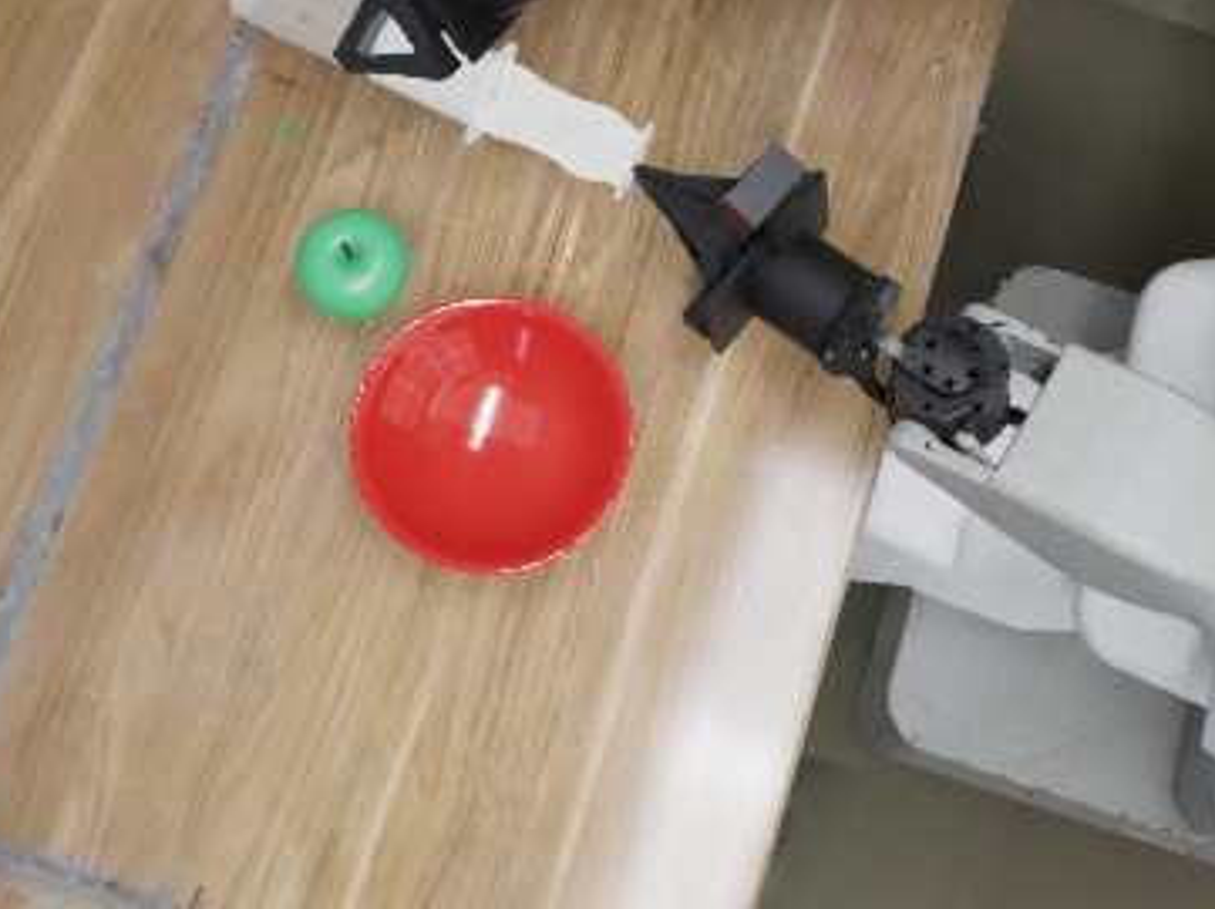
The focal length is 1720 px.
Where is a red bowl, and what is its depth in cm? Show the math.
Position in the image: (452, 476)
Endpoints: (350, 435), (632, 435)
Span in the image = 632 - 350 = 282 px
Real span ≈ 16.2 cm
Depth = focal length * real span / span in the image = 1720 * 16.2 / 282 = 98.8 cm
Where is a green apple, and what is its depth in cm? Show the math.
Position in the image: (355, 267)
Endpoints: (353, 208), (353, 322)
Span in the image = 322 - 208 = 114 px
Real span ≈ 6.7 cm
Depth = focal length * real span / span in the image = 1720 * 6.7 / 114 = 101.1 cm
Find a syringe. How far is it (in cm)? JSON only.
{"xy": [519, 106], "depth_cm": 98.0}
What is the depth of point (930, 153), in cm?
111.5
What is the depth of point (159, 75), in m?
1.113
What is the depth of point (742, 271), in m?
0.926
